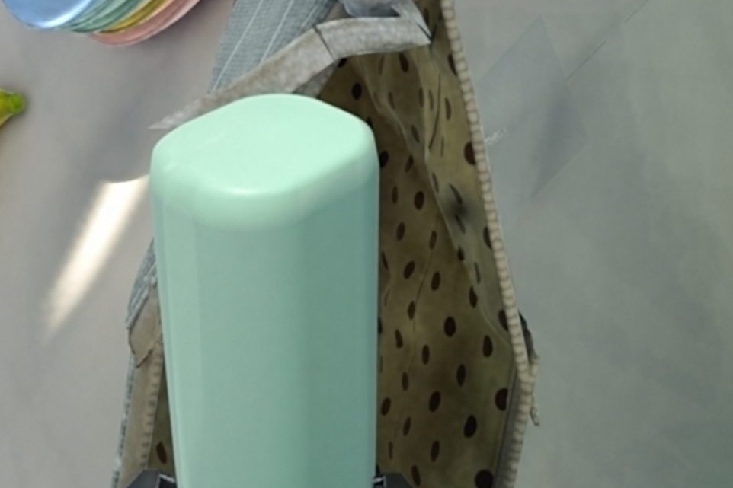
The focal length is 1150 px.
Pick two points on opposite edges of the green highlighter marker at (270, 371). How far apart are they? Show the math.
True size ≈ 2.3 cm
Opposite edges: (166, 371), (376, 371)
Size in pixels = 376 - 166 = 210 px
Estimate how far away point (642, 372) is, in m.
0.32
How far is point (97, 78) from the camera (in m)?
0.60
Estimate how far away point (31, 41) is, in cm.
66.6
